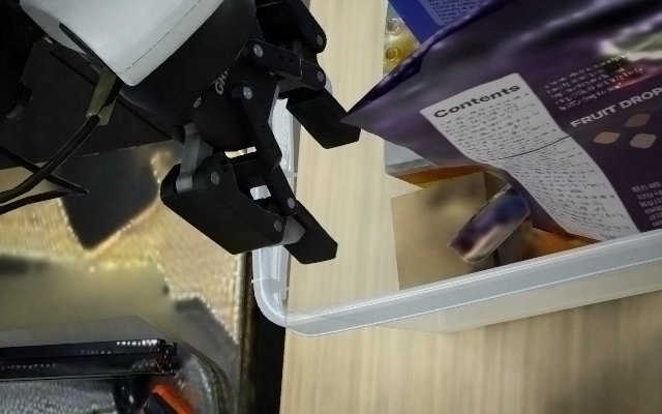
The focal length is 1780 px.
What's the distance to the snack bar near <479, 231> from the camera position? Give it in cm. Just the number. 88.8
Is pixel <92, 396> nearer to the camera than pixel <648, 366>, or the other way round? pixel <648, 366>
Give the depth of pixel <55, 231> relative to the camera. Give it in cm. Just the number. 129.2
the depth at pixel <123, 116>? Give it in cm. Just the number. 238.9
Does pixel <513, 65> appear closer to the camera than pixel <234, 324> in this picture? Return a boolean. true
